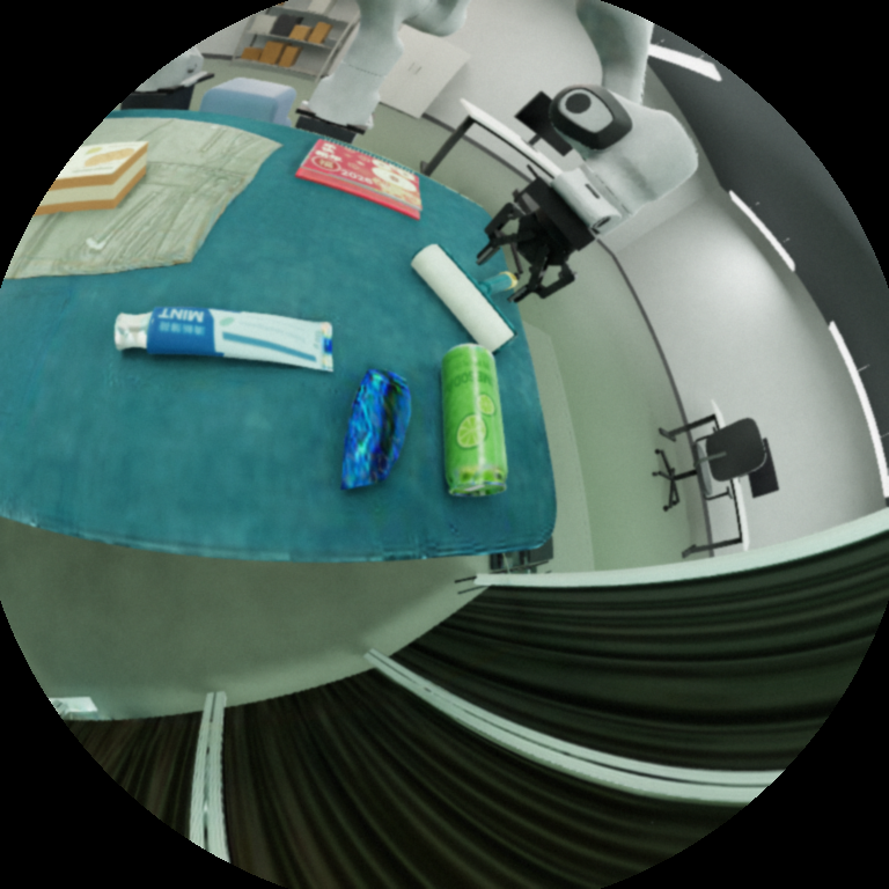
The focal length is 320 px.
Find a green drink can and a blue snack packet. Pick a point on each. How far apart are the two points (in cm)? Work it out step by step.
Green drink can: pixel (486, 468), depth: about 27.2 cm
Blue snack packet: pixel (365, 460), depth: about 25.2 cm
Difference in the image plane: about 9.9 cm
Depth difference = 27.2 - 25.2 = 2.0 cm
Straight-line distance = sqrt(difference in the image plane^2 + depth difference^2) = sqrt(9.9^2 + 2.0^2) = 10.1 cm
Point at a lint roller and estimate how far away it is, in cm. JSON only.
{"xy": [483, 311], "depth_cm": 37.2}
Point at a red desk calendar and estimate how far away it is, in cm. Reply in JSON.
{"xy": [366, 175], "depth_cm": 39.6}
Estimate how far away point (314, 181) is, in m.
0.336
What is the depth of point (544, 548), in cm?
141.2
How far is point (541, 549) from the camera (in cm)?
138.0
